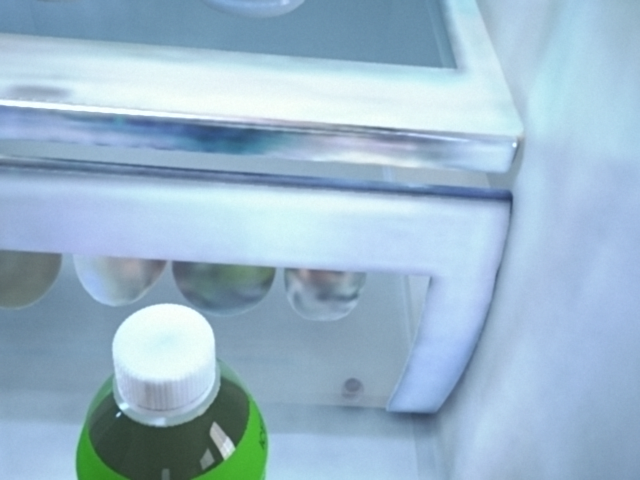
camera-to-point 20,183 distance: 0.301 m
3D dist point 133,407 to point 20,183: 0.141 m
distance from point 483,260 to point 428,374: 0.085 m
